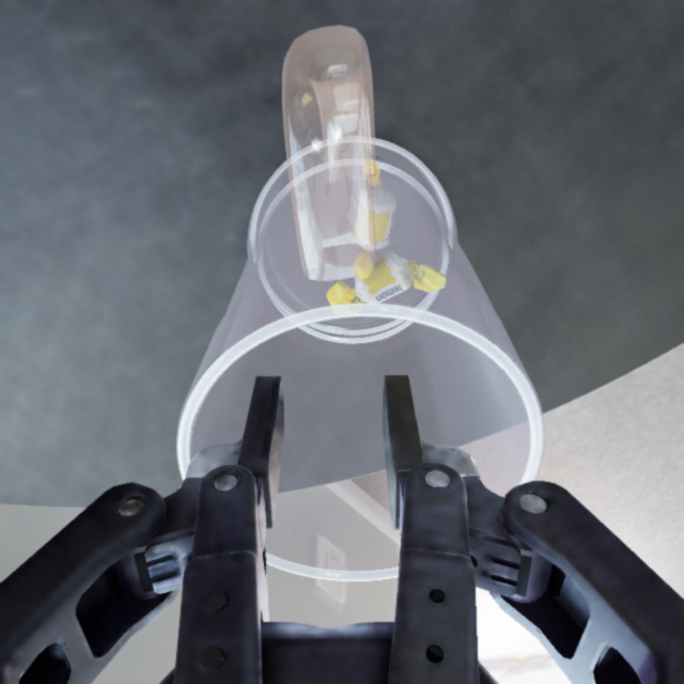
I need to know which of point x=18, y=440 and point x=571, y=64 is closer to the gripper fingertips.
point x=571, y=64
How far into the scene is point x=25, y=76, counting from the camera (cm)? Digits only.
22.8
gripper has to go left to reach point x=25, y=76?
Yes.
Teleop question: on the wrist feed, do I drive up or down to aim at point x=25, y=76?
up
